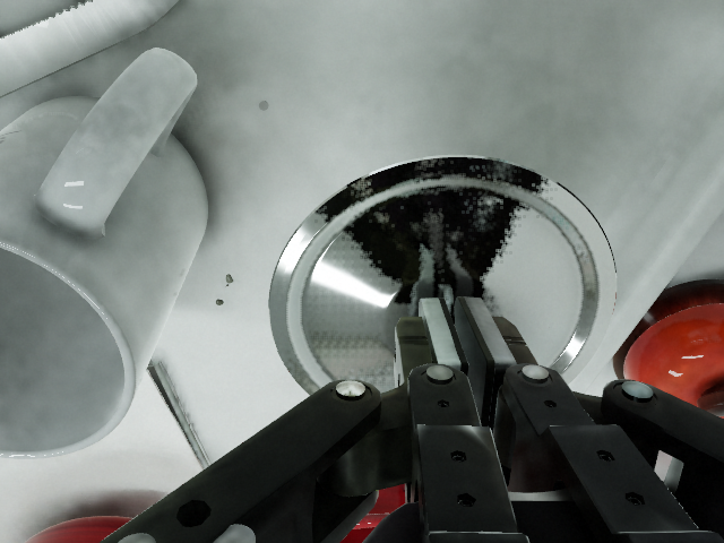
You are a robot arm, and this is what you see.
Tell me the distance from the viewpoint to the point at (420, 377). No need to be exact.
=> The camera is 0.12 meters from the point at (420, 377).
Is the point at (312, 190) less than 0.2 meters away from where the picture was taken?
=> no
